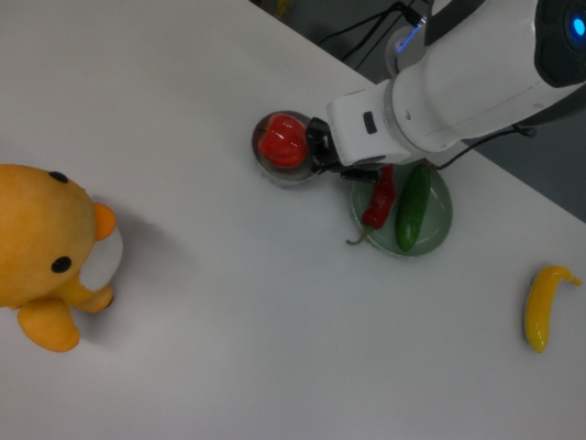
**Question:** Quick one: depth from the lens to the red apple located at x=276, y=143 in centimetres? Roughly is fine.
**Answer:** 48 centimetres or so.

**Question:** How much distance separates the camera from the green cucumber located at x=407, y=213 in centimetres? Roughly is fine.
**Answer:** That's 55 centimetres.

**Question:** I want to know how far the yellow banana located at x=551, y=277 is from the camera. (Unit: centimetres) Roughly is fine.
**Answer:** It's about 60 centimetres away.

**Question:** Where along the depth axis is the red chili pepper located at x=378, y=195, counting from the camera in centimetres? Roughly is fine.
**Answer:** Depth: 54 centimetres.

